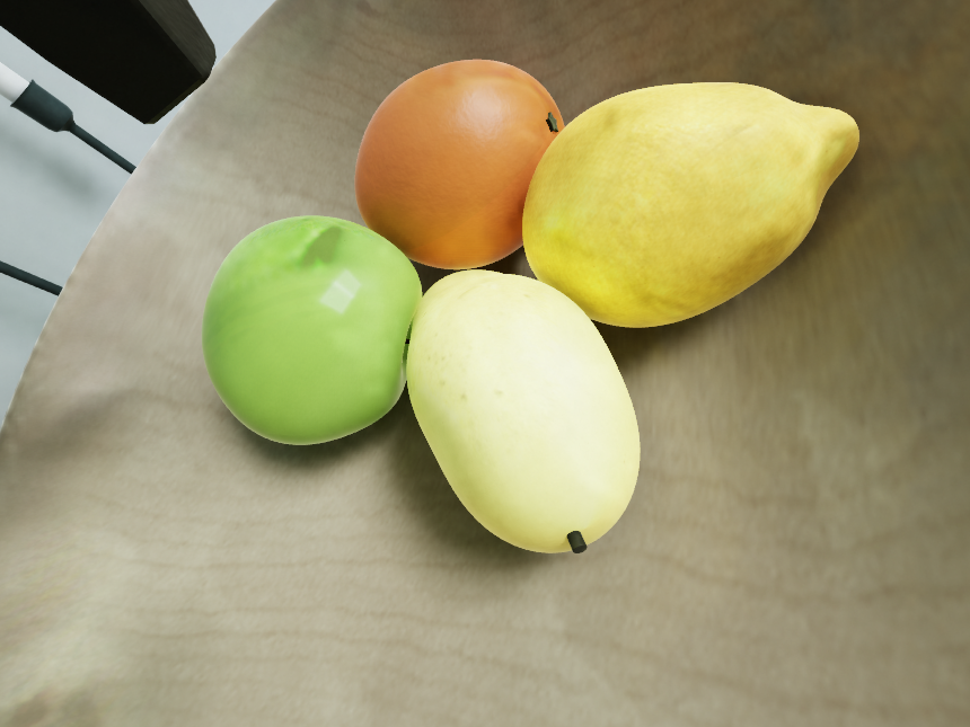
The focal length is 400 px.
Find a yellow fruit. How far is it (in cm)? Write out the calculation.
Position in the image: (700, 235)
Opposite edges: (566, 126), (788, 256)
Size in the image = √((788 - 566)² + (256 - 126)²) = 257 px
Physical size ≈ 6.3 cm
Depth = focal length × physical size / size in the image = 400 × 6.3 / 257 = 9.8 cm
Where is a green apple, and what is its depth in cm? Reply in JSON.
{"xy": [305, 298], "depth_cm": 11.9}
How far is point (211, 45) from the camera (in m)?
0.07
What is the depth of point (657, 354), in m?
0.14
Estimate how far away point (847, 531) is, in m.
0.08
